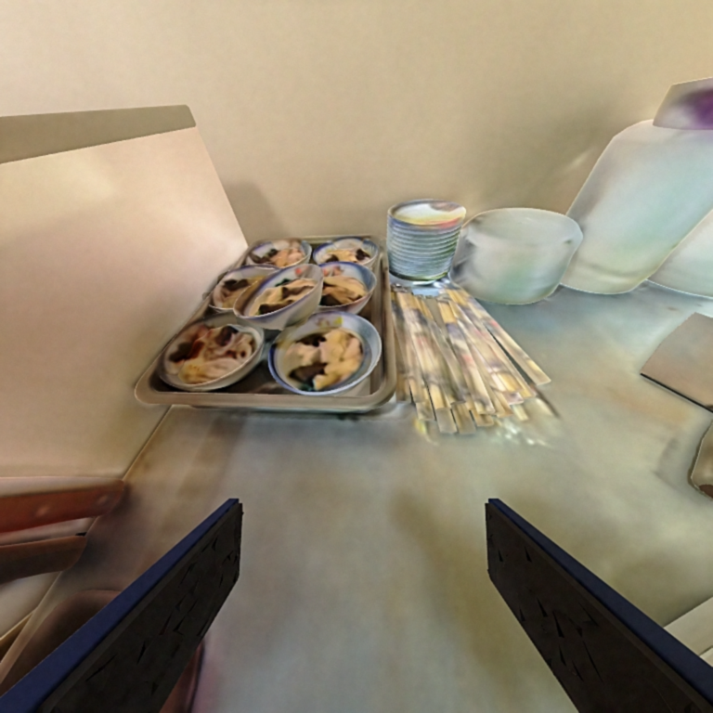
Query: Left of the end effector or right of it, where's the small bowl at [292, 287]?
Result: It's left for the small bowl at [292, 287].
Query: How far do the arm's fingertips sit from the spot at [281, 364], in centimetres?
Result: Approximately 21.4 cm.
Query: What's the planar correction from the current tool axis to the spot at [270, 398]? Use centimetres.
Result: It's 8.7 cm left and 3.8 cm up in the gripper's frame.
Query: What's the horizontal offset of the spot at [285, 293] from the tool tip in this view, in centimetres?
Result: About 9.6 cm left.
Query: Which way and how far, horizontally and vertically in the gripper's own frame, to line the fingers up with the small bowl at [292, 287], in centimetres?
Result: Go 9.0 cm left and 18.2 cm up.
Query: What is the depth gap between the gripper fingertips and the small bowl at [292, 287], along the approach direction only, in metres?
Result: It's 0.200 m.
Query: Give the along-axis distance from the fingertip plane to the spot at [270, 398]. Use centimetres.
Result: The spot at [270, 398]: 13.1 cm.
